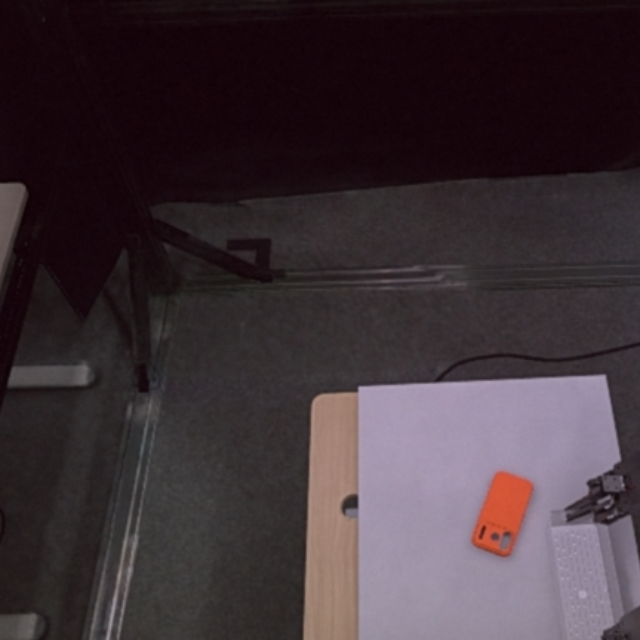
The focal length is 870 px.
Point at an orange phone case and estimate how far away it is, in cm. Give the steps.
Pixel: (508, 494)
Endpoints: (488, 551), (516, 475)
Apparent span = sqrt((516 - 488)^2 + (551 - 475)^2) = 81 px
True span: about 15.4 cm
Depth = focal length * true span / apparent span = 870 * 15.4 / 81 = 165.4 cm
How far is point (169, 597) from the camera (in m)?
2.20
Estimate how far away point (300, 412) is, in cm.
247.7
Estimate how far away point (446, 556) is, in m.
1.56
